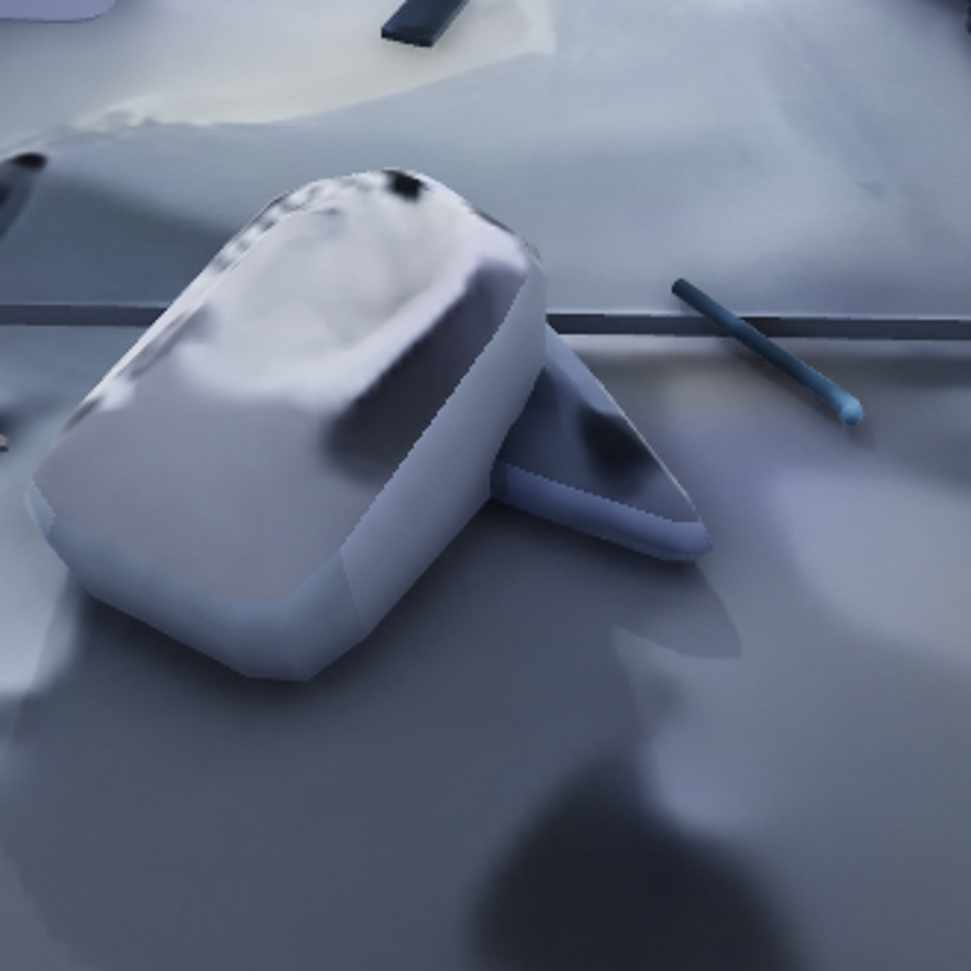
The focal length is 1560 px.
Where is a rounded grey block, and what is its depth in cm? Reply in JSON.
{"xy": [350, 388], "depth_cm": 28.9}
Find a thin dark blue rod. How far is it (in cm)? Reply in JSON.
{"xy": [852, 403], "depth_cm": 34.7}
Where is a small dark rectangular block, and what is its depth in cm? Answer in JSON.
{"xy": [423, 30], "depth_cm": 48.0}
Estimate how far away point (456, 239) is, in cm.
30.7
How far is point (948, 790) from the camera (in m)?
0.277
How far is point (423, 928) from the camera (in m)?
0.257
